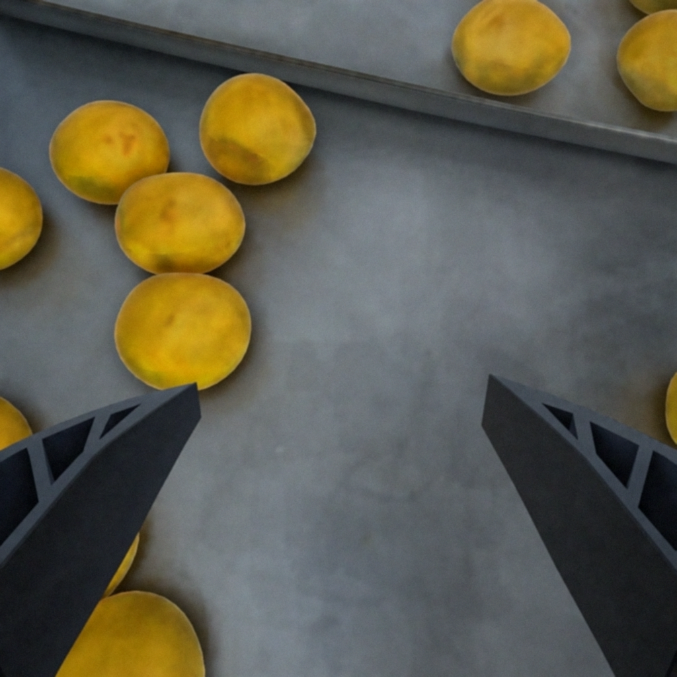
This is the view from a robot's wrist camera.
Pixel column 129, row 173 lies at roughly 0.281 metres from the camera.
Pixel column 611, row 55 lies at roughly 0.354 metres from the camera.
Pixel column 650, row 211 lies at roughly 0.307 metres from the camera.
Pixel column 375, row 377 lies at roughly 0.265 metres from the camera.
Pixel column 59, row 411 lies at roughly 0.256 metres from the camera.
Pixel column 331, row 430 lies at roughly 0.254 metres from the camera.
